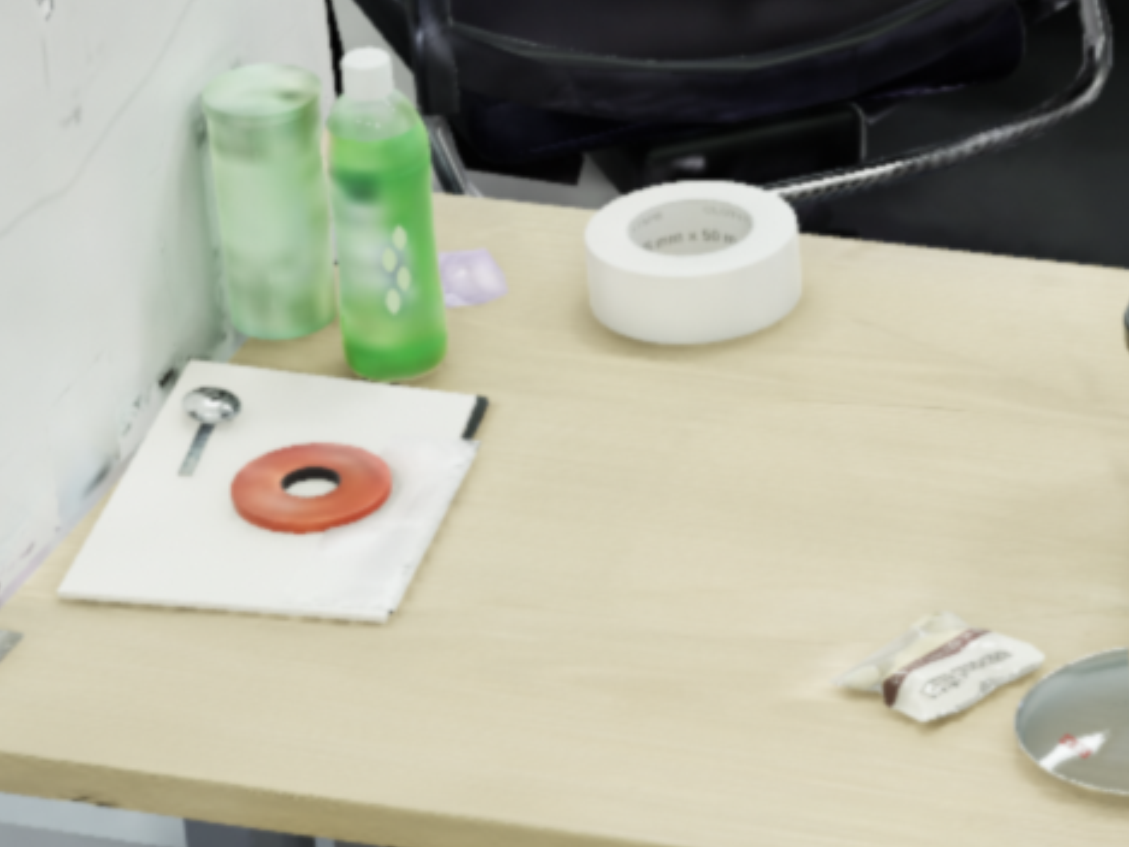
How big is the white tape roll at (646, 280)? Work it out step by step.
Real size: about 13.3 cm
Opposite edges: (587, 262), (798, 262)
Apparent size = 798 - 587 = 211 px
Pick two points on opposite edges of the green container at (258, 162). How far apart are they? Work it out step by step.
Real size: about 17.3 cm
Opposite edges: (259, 65), (279, 339)
Apparent size = sqrt((279 - 259)^2 + (339 - 65)^2) = 275 px
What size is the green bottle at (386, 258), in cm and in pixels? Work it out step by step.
Real size: about 21.3 cm
Opposite edges: (364, 48), (400, 379)
Apparent size = sqrt((400 - 364)^2 + (379 - 48)^2) = 333 px
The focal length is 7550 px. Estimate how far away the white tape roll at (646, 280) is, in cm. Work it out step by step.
Depth = focal length * real size / apparent size = 7550 * 13.3 / 211 = 475.9 cm
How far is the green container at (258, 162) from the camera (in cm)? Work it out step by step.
Depth = focal length * real size / apparent size = 7550 * 17.3 / 275 = 475.0 cm
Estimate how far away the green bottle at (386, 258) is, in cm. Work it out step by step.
Depth = focal length * real size / apparent size = 7550 * 21.3 / 333 = 482.9 cm
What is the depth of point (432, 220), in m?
4.68
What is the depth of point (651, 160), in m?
5.86
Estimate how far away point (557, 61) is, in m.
5.72
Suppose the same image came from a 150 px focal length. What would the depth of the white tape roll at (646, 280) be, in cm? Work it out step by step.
Depth = focal length * real size / apparent size = 150 * 13.3 / 211 = 9.5 cm
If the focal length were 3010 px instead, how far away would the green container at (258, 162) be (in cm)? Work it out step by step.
Depth = focal length * real size / apparent size = 3010 * 17.3 / 275 = 189.4 cm
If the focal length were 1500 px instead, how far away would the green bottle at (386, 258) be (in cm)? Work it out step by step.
Depth = focal length * real size / apparent size = 1500 * 21.3 / 333 = 95.9 cm
